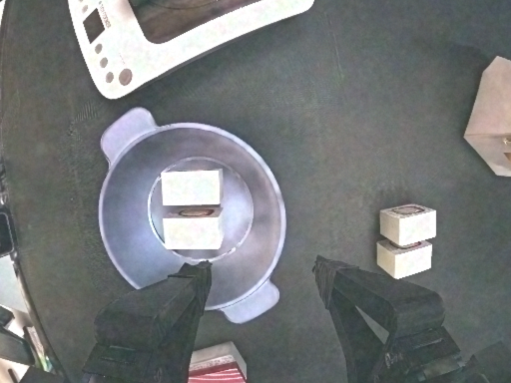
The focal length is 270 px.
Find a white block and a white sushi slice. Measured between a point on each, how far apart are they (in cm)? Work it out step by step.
White block: at (409, 221), depth: about 17.6 cm
White sushi slice: at (186, 232), depth: about 17.1 cm
Gap across the image: about 16.1 cm
Depth gap = 17.6 - 17.1 = 0.5 cm
Straight-line distance = sqrt(gap across the image^2 + depth gap^2) = sqrt(16.1^2 + 0.5^2) = 16.1 cm
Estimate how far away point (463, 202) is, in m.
0.212
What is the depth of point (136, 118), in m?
0.153
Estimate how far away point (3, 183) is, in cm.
21.2
